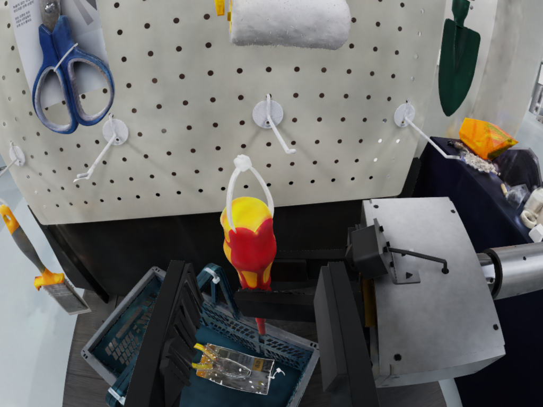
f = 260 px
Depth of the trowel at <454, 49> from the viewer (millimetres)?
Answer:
I'd estimate 171 millimeters.
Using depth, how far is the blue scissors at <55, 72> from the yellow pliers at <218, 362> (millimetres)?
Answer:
Looks like 472 millimeters.
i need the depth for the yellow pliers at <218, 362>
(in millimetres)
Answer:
About 398 millimeters.
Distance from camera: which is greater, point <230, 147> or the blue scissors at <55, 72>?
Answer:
Farther: point <230, 147>
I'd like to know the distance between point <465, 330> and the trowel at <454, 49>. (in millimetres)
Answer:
About 234 millimeters, straight-line.
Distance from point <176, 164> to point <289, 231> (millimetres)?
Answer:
224 millimeters
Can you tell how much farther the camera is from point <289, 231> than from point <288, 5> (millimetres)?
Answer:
310 millimeters farther.
